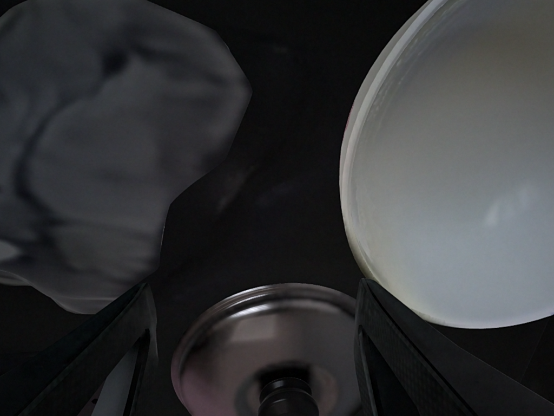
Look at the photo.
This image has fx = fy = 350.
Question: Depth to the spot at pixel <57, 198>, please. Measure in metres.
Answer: 0.138 metres

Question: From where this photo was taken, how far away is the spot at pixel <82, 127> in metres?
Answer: 0.129 metres

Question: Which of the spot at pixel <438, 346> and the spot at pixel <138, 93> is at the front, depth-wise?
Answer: The spot at pixel <438, 346>

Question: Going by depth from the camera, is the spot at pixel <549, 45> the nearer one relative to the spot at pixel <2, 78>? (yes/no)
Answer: No

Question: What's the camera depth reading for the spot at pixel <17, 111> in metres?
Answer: 0.134 metres

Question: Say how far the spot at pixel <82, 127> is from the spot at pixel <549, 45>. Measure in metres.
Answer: 0.205 metres

